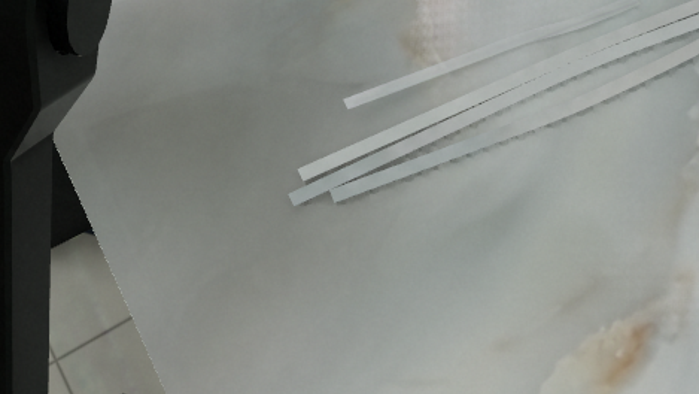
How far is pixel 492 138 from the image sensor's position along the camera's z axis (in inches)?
24.37

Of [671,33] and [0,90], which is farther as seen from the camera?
[671,33]

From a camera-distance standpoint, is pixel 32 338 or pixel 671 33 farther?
pixel 671 33

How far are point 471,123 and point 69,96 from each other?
33.7 centimetres

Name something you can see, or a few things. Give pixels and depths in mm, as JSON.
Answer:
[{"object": "white strip", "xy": [519, 127], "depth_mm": 621}]

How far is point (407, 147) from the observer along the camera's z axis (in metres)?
0.620

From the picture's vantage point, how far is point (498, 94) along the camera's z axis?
62.9 centimetres

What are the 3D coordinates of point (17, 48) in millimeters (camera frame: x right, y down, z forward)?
(-112, -50, 305)

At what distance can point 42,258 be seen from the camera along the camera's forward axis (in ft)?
1.257

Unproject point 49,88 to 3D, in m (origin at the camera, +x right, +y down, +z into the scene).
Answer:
(-0.106, -0.038, 0.322)

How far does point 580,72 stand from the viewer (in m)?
0.631

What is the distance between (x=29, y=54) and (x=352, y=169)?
331 millimetres

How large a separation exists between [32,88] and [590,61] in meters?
0.426

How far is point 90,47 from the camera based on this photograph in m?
0.330

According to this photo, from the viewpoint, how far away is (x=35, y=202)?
36.4cm

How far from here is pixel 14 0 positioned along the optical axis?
0.975 ft

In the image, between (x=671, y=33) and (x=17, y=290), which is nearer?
(x=17, y=290)
